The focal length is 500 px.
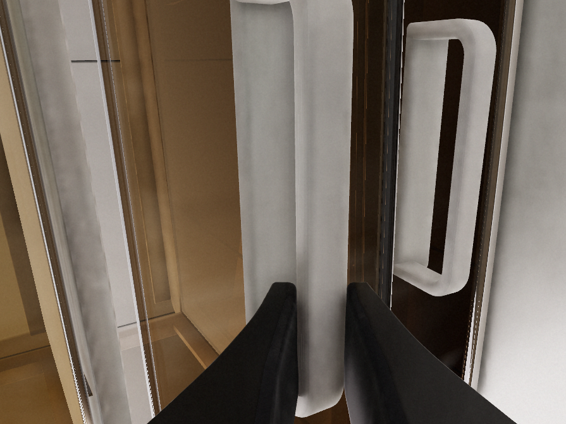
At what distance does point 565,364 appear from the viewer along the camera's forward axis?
0.223 meters

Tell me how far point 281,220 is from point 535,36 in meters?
0.156

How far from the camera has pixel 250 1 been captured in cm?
11.4

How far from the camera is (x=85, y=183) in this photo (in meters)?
0.149

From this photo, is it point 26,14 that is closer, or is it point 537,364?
point 26,14

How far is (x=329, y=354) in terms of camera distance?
11.1 cm

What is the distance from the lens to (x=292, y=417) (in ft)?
0.343

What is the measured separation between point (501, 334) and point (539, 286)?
39 mm

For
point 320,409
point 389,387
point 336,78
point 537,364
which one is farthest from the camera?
point 537,364

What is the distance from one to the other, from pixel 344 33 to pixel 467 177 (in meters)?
0.097

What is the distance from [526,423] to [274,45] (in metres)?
0.234

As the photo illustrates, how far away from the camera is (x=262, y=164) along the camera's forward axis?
0.417ft

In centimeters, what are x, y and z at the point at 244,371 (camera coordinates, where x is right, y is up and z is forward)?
(-0.6, -2.5, 7.9)

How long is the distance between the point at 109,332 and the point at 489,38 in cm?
15.4

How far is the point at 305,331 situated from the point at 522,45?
0.593ft

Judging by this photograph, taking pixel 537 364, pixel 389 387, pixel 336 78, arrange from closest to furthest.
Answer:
pixel 389 387 < pixel 336 78 < pixel 537 364

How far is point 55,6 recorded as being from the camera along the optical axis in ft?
0.446

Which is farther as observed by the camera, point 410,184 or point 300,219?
point 410,184

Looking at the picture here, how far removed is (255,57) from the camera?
12.0 cm

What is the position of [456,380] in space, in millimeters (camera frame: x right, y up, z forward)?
(27, -26, 74)

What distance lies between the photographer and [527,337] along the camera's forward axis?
23.9 cm

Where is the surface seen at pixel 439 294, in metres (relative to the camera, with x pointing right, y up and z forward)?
(0.060, -0.032, 0.187)

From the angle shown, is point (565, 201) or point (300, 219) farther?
point (565, 201)
